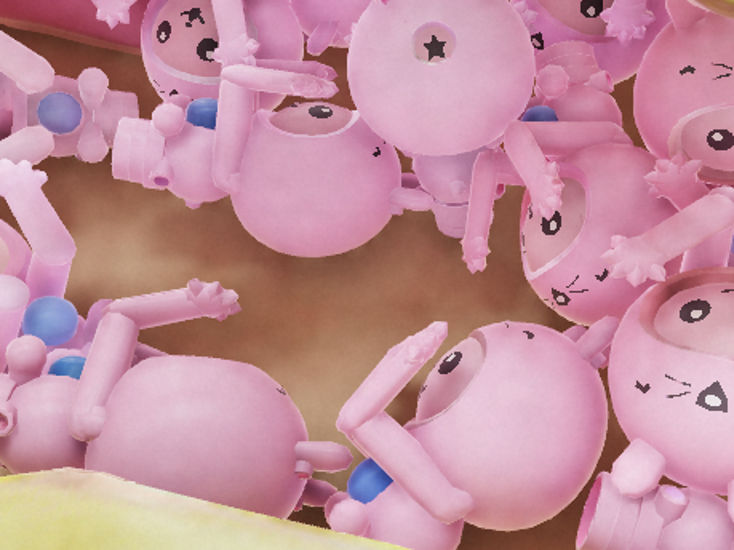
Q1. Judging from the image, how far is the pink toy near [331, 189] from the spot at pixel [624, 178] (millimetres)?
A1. Approximately 90 mm.

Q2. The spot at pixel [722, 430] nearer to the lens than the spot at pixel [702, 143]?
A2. Yep.

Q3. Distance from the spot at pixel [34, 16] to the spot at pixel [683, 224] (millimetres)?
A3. Approximately 295 mm.

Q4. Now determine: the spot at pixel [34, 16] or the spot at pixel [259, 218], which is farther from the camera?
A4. The spot at pixel [34, 16].

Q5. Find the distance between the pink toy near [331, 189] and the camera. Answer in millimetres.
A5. Approximately 304 mm.

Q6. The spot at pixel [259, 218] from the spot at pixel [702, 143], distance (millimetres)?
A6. Approximately 139 mm.

